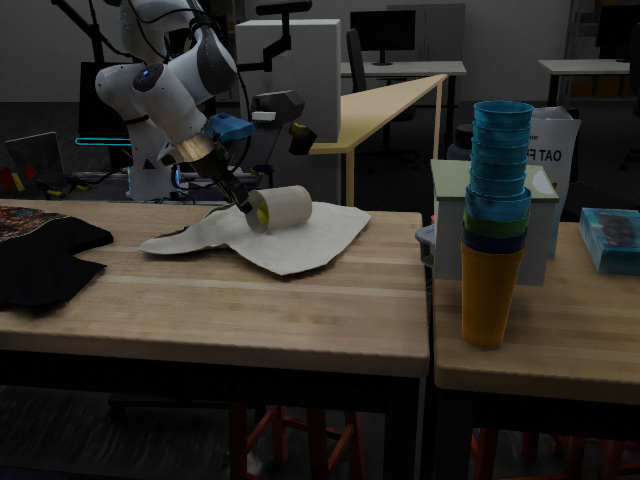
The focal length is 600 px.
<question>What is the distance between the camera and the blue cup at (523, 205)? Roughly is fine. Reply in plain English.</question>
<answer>The blue cup at (523, 205) is at a depth of 0.79 m.</answer>
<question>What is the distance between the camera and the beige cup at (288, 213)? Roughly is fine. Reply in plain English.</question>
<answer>The beige cup at (288, 213) is at a depth of 1.26 m.</answer>
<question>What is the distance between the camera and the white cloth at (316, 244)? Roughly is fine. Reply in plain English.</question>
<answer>The white cloth at (316, 244) is at a depth of 1.23 m.</answer>
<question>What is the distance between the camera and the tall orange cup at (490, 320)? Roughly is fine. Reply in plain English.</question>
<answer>The tall orange cup at (490, 320) is at a depth of 0.86 m.</answer>
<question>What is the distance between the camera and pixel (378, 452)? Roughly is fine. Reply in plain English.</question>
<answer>Pixel (378, 452) is at a depth of 2.03 m.</answer>
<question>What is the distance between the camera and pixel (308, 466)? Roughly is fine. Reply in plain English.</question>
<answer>Pixel (308, 466) is at a depth of 1.98 m.</answer>
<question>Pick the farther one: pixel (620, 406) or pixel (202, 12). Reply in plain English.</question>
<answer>Seen from the camera, of pixel (620, 406) and pixel (202, 12) the further one is pixel (202, 12).</answer>
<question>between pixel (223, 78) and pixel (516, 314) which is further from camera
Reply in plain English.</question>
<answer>Given pixel (223, 78) and pixel (516, 314), the farther one from the lens is pixel (223, 78).</answer>
